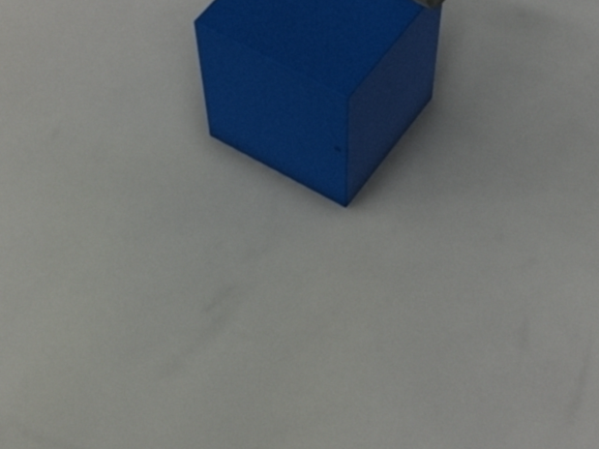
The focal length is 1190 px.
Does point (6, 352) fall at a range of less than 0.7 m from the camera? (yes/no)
yes
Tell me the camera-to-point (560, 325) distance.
The distance between the lens and point (560, 325) is 0.319 m.
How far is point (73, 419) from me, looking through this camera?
In this image, the depth of point (73, 419) is roughly 0.307 m.
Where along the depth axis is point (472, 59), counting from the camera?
The camera sees point (472, 59) at a depth of 0.372 m.
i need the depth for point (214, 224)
The depth of point (214, 224) is 0.340 m.
